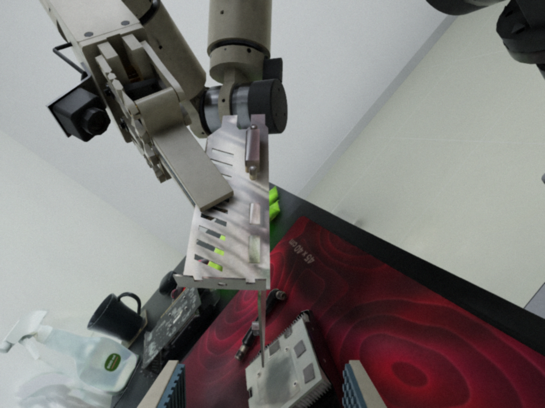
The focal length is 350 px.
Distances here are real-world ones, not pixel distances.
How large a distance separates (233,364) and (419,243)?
1119 mm

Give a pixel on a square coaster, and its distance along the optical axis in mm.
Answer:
[129,345], 843 mm

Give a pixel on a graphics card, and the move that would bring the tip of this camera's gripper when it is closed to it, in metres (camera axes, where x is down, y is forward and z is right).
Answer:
(178,326), offset (0.147, 0.470, -0.166)

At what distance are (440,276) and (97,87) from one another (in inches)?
13.05

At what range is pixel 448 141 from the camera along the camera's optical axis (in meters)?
1.660

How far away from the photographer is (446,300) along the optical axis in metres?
0.307

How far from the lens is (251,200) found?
0.631 ft

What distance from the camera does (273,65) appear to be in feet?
1.666

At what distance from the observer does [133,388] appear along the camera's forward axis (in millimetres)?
682

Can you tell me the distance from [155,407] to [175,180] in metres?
0.123

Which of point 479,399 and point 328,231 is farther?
point 328,231

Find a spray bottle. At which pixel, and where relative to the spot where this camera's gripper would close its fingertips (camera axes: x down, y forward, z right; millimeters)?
(99,366), offset (245, 529, -336)

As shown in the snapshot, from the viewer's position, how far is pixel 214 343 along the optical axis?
555 millimetres

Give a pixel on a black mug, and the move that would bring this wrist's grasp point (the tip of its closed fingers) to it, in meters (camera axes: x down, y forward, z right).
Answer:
(108, 320), offset (0.199, 0.660, -0.382)

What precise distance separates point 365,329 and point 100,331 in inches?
27.85

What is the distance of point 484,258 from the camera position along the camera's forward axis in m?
1.149

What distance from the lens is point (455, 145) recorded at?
1.610 meters

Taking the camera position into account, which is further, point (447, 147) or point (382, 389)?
point (447, 147)

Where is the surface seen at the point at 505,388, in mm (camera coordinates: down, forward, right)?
(125, 235, 158)

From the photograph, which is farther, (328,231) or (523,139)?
(523,139)

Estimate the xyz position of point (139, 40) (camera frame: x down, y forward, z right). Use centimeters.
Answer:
(-10.3, 21.9, -8.4)
